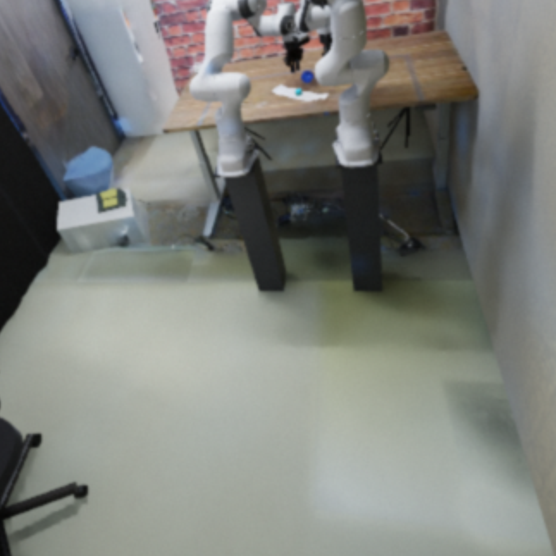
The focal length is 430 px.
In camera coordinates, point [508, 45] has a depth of 1.43 m.
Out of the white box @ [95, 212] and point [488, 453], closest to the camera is point [488, 453].
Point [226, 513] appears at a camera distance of 1.85 m.
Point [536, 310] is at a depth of 1.54 m.
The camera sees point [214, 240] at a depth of 2.77 m.
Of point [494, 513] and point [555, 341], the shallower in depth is point [555, 341].
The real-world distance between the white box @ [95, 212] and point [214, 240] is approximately 0.84 m.
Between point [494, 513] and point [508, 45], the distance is 1.56 m.
